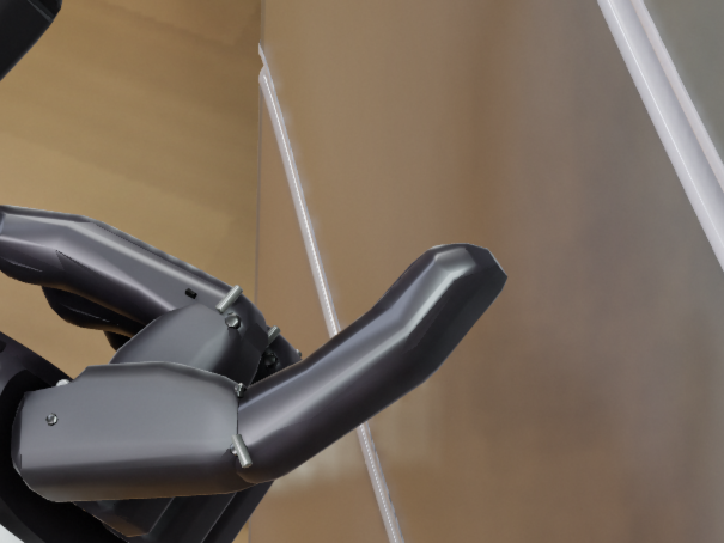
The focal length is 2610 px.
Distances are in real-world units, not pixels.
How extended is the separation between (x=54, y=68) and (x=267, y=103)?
0.839 metres

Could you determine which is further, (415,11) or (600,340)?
(415,11)

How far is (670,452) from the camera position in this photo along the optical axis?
548 millimetres

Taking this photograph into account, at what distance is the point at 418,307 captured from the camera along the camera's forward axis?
1.483ft

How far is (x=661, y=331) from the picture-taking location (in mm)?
535

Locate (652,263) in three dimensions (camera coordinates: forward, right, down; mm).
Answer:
(530, 59, -2)

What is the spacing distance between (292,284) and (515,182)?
0.374 metres

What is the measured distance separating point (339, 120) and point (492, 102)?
0.203 meters

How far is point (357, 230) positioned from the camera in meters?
0.824

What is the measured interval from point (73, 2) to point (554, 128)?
1273 millimetres

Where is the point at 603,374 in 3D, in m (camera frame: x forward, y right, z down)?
(0.581, 0.054, 0.023)

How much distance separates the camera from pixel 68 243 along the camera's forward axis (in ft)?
1.651

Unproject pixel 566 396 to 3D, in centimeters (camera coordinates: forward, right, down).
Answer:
(61.5, 4.8, 2.9)

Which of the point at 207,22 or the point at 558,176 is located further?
the point at 207,22

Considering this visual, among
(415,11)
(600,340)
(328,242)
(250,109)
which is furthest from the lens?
(250,109)

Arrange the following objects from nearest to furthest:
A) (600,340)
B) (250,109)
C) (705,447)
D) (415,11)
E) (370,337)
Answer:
1. (370,337)
2. (705,447)
3. (600,340)
4. (415,11)
5. (250,109)

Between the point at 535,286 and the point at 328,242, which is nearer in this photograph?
the point at 535,286

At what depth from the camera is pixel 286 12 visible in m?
0.890

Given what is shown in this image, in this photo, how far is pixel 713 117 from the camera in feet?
1.567

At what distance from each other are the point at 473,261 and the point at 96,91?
1.341m

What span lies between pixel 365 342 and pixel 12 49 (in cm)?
10.7

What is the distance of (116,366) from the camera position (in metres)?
0.469

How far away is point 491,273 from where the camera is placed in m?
0.455
